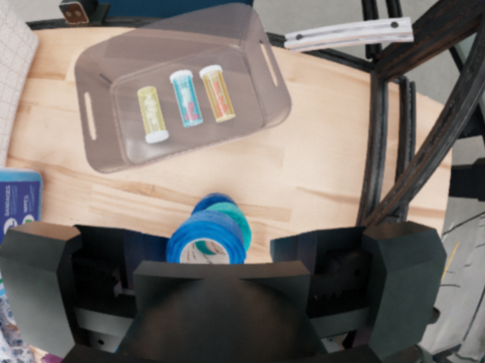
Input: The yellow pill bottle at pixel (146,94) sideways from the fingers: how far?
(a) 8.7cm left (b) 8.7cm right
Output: a
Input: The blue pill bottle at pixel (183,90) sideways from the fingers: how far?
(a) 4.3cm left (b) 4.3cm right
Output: a
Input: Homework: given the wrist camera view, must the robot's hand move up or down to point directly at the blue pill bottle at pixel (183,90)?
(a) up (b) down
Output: a
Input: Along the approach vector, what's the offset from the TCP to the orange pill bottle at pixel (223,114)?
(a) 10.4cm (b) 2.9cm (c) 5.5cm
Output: a
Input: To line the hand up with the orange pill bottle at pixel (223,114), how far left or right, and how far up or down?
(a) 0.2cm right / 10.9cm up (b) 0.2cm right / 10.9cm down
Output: a
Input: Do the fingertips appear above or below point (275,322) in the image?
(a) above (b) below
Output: a
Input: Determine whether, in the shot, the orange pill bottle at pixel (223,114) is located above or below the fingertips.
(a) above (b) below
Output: a
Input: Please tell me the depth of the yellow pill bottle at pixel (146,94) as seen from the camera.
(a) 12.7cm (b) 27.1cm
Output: b
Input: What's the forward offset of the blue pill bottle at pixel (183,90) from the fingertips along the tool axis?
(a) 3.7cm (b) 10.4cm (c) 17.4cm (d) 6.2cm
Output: b
